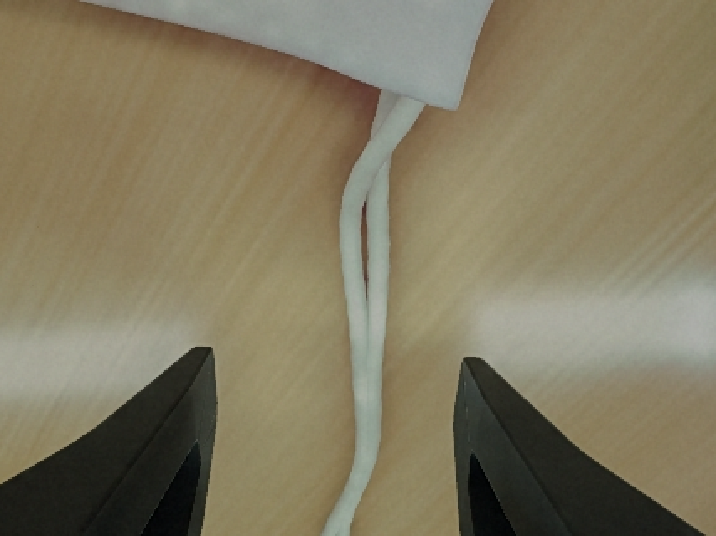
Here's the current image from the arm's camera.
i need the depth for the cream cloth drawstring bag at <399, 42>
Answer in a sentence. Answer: Its depth is about 9.0 centimetres.
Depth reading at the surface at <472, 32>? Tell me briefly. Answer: 9.0 centimetres from the camera.
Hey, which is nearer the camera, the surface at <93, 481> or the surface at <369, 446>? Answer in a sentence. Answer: The surface at <93, 481> is closer.
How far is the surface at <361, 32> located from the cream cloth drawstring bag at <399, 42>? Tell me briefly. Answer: Straight line: 0.5 centimetres.
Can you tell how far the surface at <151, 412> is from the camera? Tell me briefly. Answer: 8.6 centimetres, roughly.
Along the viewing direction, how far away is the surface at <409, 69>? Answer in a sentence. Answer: The surface at <409, 69> sits about 9.1 centimetres away.
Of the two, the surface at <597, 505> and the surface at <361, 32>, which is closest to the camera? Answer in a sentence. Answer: The surface at <597, 505> is closer to the camera.
